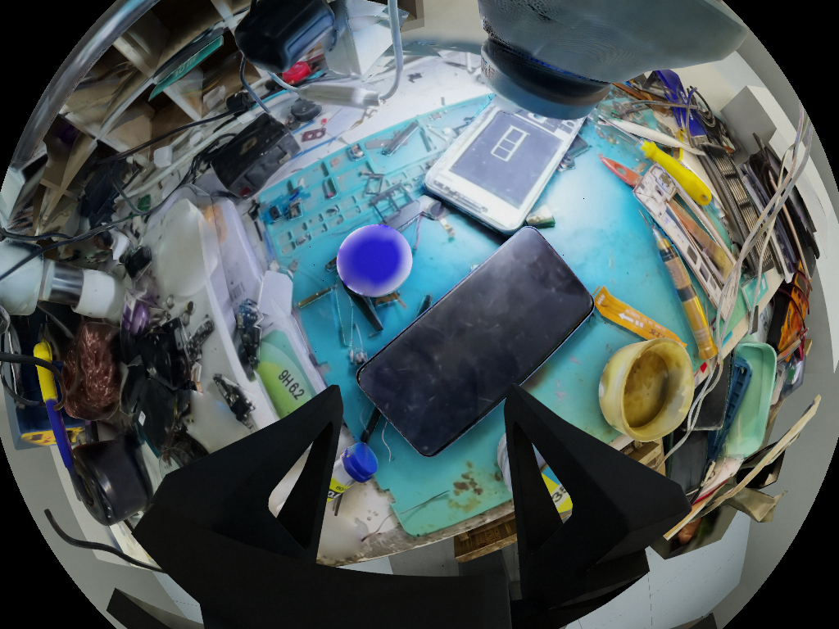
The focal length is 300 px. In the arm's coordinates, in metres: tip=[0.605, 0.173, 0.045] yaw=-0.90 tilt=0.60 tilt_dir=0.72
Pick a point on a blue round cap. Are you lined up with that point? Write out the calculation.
Blue round cap: at (373, 247)
Where the gripper would land, going straight down: (429, 378)
Gap right in the picture ≈ -0.038 m
Gap up in the picture ≈ 0.082 m
Picture right, in the arm's axes = (cos(yaw), sin(yaw)) = (cos(-0.90), sin(-0.90)) = (0.622, -0.783)
Picture up, in the arm's axes = (-sin(yaw), cos(yaw)) = (0.783, 0.622)
Move = gap right × picture right + gap up × picture up = -0.038 × (0.622, -0.783) + 0.082 × (0.783, 0.622) = (0.041, 0.081) m
Target = tip + move = (0.605, 0.173) + (0.041, 0.081) = (0.646, 0.254) m
Distance to move = √(0.041² + 0.081²) = 0.091 m
Lined up (within 0.02 m)? 0.091 ≥ 0.02, so no
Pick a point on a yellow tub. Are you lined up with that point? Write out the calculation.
Yellow tub: at (651, 394)
Where the gripper would land, going straight down: (429, 378)
Gap right in the picture ≈ 0.171 m
Gap up in the picture ≈ -0.017 m
Picture right, in the arm's axes = (cos(yaw), sin(yaw)) = (cos(-0.90), sin(-0.90)) = (0.622, -0.783)
Picture up, in the arm's axes = (-sin(yaw), cos(yaw)) = (0.783, 0.622)
Move = gap right × picture right + gap up × picture up = 0.171 × (0.622, -0.783) + (-0.017) × (0.783, 0.622) = (0.093, -0.144) m
Target = tip + move = (0.605, 0.173) + (0.093, -0.144) = (0.698, 0.029) m
Distance to move = √(0.093² + (-0.144)²) = 0.171 m
Lined up (within 0.02 m)? 0.171 ≥ 0.02, so no
